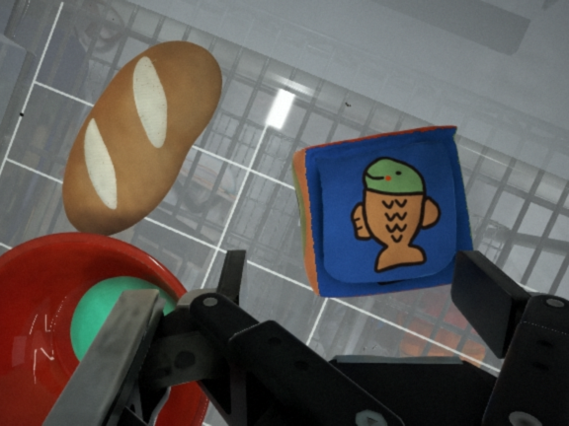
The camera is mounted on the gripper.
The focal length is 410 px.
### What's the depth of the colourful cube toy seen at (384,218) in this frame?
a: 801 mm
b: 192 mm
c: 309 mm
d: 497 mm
b

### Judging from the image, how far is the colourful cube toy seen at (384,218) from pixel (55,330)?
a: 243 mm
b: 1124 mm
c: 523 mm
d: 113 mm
a

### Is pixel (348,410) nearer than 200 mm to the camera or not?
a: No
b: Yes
b

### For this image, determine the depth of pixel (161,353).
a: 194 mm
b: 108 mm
b

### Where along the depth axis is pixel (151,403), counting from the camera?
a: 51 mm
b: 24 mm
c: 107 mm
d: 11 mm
c

